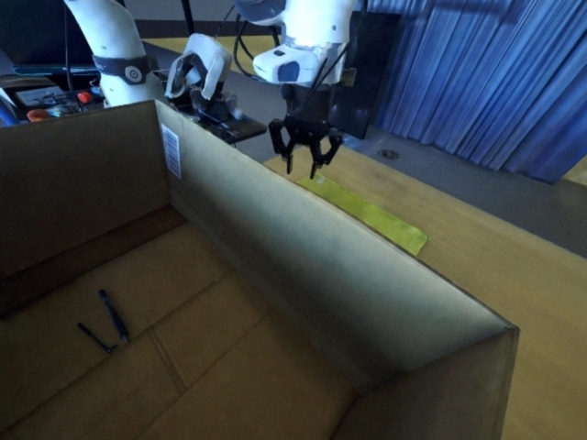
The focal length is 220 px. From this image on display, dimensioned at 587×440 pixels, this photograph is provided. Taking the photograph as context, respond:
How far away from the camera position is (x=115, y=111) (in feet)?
0.978

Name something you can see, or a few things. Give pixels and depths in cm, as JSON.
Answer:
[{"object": "white vr headset", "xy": [198, 70], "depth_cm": 60.0}, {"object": "pen", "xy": [116, 319], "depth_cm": 32.8}]

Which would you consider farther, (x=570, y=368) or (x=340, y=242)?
(x=570, y=368)

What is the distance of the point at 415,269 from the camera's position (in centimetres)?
14.0

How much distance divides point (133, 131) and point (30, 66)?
0.880 meters

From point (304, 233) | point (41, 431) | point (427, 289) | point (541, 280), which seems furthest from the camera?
point (541, 280)

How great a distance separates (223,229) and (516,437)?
46.8 centimetres

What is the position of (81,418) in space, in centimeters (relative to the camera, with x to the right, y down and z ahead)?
(-25.7, 24.0, 26.1)

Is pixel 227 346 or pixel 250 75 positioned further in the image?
pixel 250 75

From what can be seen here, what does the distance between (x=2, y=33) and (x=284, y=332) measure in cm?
122.9

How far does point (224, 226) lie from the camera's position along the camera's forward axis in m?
0.302

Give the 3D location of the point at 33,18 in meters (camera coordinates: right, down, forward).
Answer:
(-0.819, -0.634, 0.679)

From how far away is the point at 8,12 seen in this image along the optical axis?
2.135 ft

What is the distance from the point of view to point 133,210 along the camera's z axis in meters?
0.380

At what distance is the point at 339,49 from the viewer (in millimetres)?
286

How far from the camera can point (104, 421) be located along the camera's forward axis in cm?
26.0

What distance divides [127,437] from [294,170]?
63.2cm

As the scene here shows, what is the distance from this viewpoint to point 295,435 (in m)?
0.258
